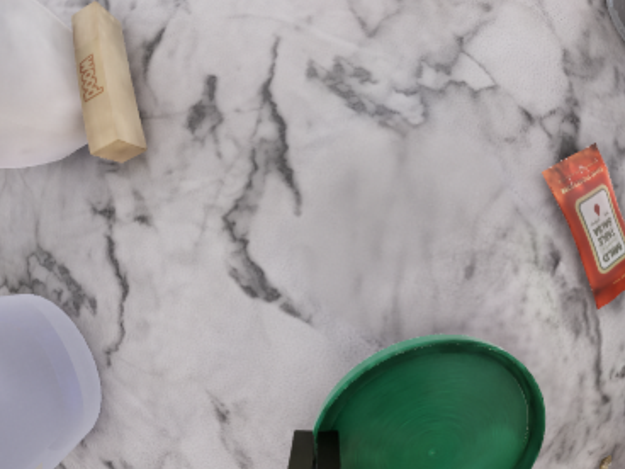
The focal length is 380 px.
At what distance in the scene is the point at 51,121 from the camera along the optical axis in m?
0.12

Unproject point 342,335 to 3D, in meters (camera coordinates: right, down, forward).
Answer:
(0.012, 0.041, 0.154)

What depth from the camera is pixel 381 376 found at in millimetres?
114

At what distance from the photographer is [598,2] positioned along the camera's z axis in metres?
0.14

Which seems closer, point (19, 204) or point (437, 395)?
point (437, 395)

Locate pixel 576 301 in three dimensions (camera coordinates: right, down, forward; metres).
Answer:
(0.120, 0.030, 0.144)

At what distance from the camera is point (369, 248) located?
0.498ft

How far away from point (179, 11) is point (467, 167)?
0.15 metres

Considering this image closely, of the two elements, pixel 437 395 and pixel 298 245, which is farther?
pixel 298 245

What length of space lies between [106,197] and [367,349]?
136mm

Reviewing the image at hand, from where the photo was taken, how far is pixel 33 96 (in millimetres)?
106

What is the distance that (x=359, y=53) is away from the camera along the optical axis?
150 mm

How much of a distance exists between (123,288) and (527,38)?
0.22 meters

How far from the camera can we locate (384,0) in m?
0.15

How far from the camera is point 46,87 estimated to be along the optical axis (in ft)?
0.37

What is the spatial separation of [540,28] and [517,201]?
0.289 ft
